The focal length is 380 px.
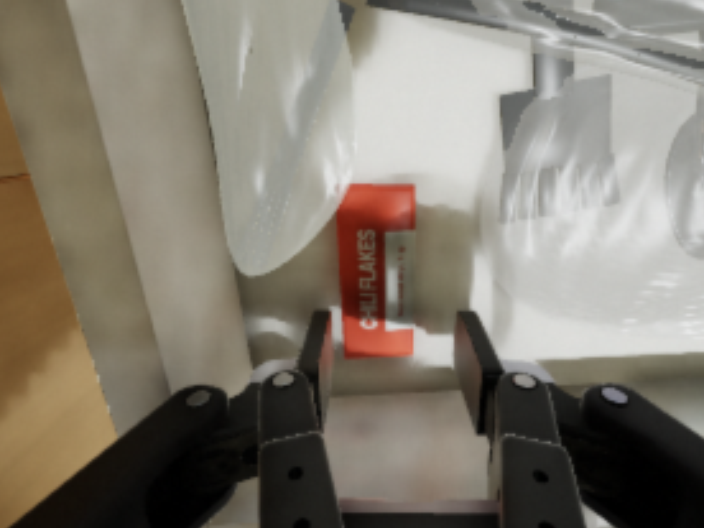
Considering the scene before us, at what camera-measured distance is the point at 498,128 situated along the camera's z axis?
122 mm

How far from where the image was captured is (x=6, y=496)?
0.214m

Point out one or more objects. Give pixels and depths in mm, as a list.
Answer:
- red spice packet (381, 332): 147 mm

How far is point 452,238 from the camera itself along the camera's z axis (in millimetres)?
136

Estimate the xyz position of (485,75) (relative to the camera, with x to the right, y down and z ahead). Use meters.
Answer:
(0.044, -0.061, 0.116)

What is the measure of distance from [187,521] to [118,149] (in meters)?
0.081

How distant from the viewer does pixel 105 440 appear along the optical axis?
28.5 centimetres

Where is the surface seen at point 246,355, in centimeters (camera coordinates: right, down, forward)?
(-4.0, 3.5, 15.4)

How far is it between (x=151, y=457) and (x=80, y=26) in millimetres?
82

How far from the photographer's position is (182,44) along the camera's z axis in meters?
0.112

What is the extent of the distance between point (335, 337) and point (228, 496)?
6.9 cm

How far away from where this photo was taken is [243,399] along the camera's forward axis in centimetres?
9.7

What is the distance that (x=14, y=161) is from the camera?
219mm

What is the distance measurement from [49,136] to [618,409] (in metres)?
0.130

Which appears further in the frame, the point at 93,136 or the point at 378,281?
the point at 378,281

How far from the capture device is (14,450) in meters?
0.218

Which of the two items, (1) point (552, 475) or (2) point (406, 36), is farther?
(2) point (406, 36)

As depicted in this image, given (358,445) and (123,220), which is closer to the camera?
(123,220)
